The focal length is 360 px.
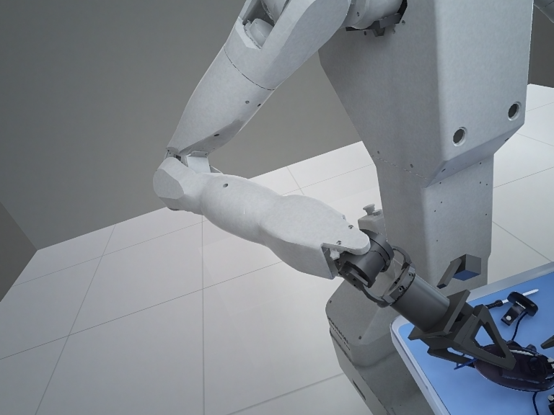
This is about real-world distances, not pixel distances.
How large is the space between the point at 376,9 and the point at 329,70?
28.3 centimetres

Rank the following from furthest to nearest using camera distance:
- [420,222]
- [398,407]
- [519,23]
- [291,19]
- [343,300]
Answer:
1. [343,300]
2. [398,407]
3. [420,222]
4. [519,23]
5. [291,19]

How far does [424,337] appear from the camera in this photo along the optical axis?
0.48m

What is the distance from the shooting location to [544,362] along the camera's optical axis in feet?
1.38

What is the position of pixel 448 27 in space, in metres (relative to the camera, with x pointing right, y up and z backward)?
(0.241, 0.254, -0.507)

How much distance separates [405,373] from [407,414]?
123mm

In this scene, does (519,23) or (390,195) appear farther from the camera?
(390,195)

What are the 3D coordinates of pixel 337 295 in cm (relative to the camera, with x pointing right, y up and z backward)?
(20.6, -30.2, -123.2)

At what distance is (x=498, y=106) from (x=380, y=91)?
0.654 ft

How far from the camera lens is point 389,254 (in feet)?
1.61

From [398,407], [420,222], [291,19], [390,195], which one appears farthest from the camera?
[398,407]

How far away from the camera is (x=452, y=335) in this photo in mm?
442

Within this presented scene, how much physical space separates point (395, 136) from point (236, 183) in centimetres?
32.3

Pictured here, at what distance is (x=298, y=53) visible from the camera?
1.875ft

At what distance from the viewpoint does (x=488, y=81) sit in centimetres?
57.3

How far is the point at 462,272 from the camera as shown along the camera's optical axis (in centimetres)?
50.9

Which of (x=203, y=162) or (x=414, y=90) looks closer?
(x=414, y=90)

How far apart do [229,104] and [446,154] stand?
0.38 meters

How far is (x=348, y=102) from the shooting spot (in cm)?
81.2

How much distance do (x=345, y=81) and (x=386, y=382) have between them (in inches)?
34.19

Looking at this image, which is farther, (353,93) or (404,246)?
(404,246)

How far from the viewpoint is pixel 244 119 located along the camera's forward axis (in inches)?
25.88

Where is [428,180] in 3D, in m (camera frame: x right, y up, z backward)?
(0.282, 0.050, -0.668)
